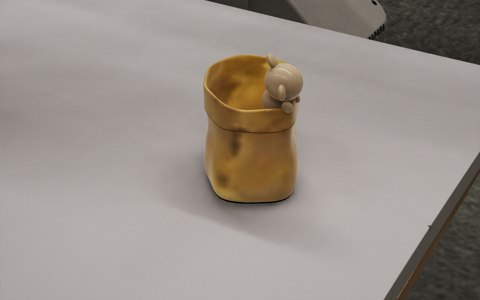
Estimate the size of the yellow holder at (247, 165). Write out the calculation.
True size ≈ 11.1 cm
Edges: (253, 54), (253, 203)
Size in pixels = 203 − 54 = 149 px
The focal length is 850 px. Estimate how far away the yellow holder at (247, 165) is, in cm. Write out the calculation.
Depth = focal length × true size / size in pixels = 850 × 11.1 / 149 = 63.3 cm
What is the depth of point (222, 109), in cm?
56.4
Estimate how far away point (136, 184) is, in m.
0.614
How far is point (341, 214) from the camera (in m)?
0.585
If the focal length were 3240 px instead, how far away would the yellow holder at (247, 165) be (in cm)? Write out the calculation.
Depth = focal length × true size / size in pixels = 3240 × 11.1 / 149 = 241.4 cm
